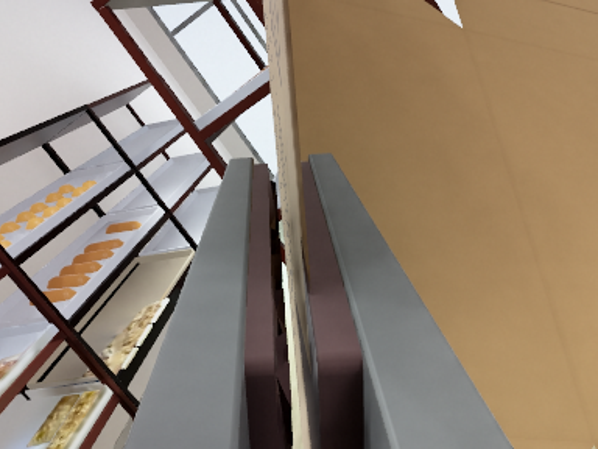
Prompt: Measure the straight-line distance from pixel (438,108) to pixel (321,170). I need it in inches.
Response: 6.0 inches

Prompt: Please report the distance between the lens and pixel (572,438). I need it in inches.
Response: 6.6 inches

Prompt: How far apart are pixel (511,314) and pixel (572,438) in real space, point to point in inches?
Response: 1.4 inches

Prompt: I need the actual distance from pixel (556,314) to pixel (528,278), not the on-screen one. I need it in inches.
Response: 0.5 inches

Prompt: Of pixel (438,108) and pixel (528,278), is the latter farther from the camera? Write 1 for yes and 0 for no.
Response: 0

